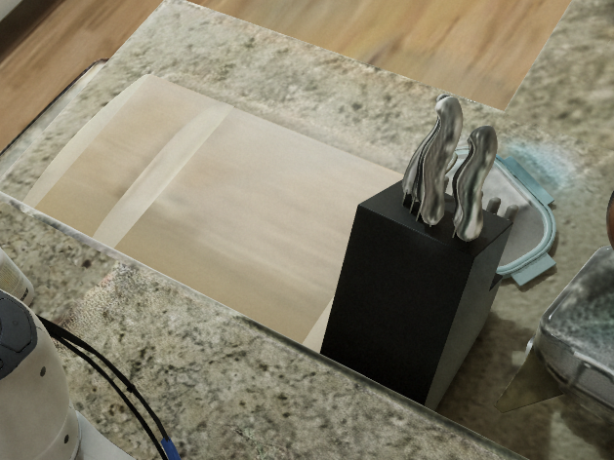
What distance is point (551, 233) from the camera at (millimetres)? Number only.
Answer: 995
Depth estimate for point (388, 97), please. Report lengths in millimetres. Number only.
Answer: 1160
Give an estimate of the distance between the knife at (468, 224) and point (226, 161). Report lengths in millimetres. Number only.
Answer: 446
What is the depth value of the knife at (468, 224) (millimetres)? Number only.
Answer: 753
Of point (226, 161) and point (451, 440), which one is farther from the camera?
Answer: point (226, 161)
Please determine whether point (390, 406) is closer to the camera than point (348, 180).
Answer: Yes
How far away from the viewer does point (239, 225) sit (millimetres)? Number only.
Answer: 1050
